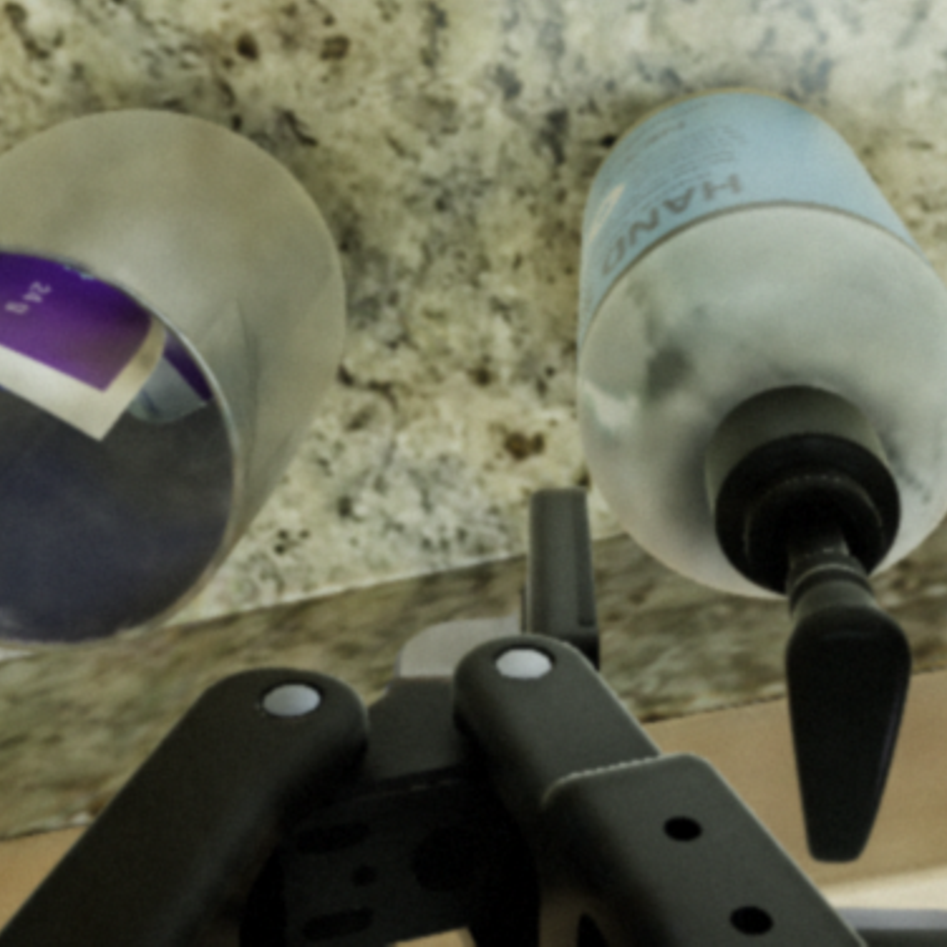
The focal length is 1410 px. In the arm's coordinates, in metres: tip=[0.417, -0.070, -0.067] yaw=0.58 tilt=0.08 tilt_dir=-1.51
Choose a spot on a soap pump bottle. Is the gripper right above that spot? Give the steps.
Soap pump bottle: pixel (776, 293)
Going straight down, the gripper lands at: (772, 443)
Error right in the picture ≈ 0.002 m
Error up in the picture ≈ 0.014 m
Picture right, in the arm's axes = (cos(yaw), sin(yaw)) = (cos(0.58), sin(0.58)) = (0.836, 0.548)
Picture up, in the arm's axes = (-sin(yaw), cos(yaw)) = (-0.548, 0.836)
Move = error right * picture right + error up * picture up = 0.002 * (0.836, 0.548) + 0.014 * (-0.548, 0.836) = (-0.006, 0.013) m
New position = tip + move = (0.417, -0.070) + (-0.006, 0.013) = (0.411, -0.057) m
Length of the move = sqrt((-0.006)^2 + 0.013^2) = 0.014 m
Lined up (within 0.02 m)? 0.014 < 0.02, so yes
